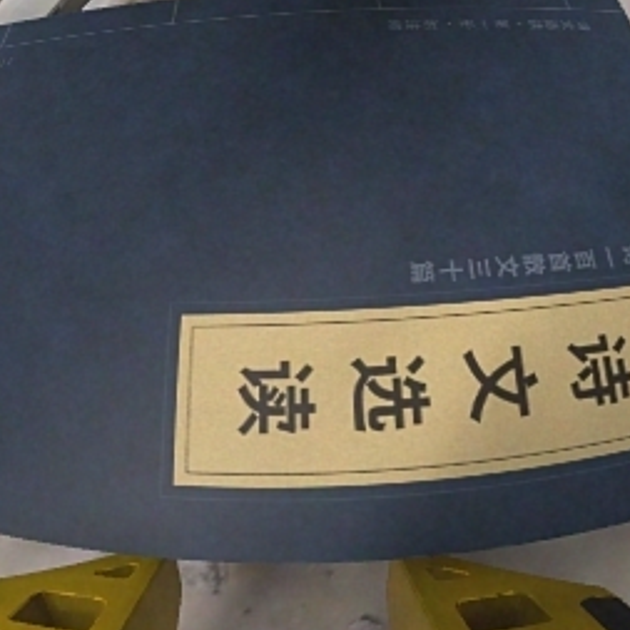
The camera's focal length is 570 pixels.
Where along the depth axis is the spot at pixel (x=125, y=133), counting from the camera?
(A) 53 mm
(B) 110 mm
(C) 76 mm
Answer: B
I'd like the distance from the camera to the dark blue book located at (x=128, y=242).
(A) 101 mm
(B) 70 mm
(C) 49 mm
Answer: A
nearer the camera? the spot at pixel (x=75, y=93) or the spot at pixel (x=68, y=489)
(A) the spot at pixel (x=68, y=489)
(B) the spot at pixel (x=75, y=93)
Answer: A
What is the distance between the camera and the spot at pixel (x=267, y=546)?
(A) 148 mm
(B) 84 mm
(C) 263 mm
Answer: B
The spot at pixel (x=461, y=564) is how far from the dark blue book located at (x=128, y=242)?
(A) 37 mm
(B) 80 mm
(C) 172 mm
Answer: B
